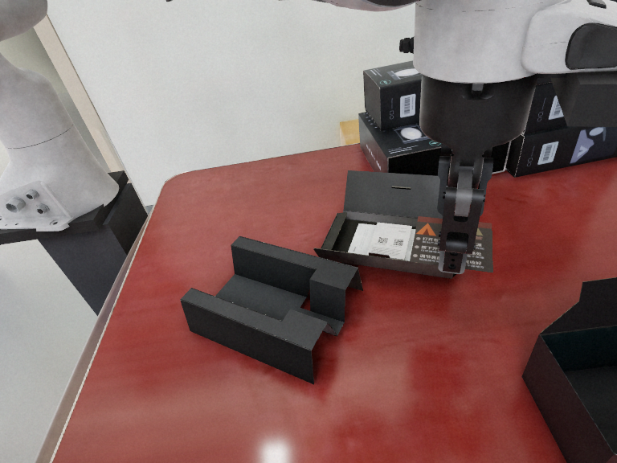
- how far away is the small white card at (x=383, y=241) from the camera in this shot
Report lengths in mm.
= 540
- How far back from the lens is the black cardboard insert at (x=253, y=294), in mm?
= 500
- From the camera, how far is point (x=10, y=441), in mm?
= 1240
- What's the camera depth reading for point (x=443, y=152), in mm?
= 321
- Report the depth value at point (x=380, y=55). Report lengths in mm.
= 1754
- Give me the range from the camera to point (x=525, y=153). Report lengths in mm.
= 596
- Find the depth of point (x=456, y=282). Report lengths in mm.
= 477
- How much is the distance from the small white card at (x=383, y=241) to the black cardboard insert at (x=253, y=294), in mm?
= 195
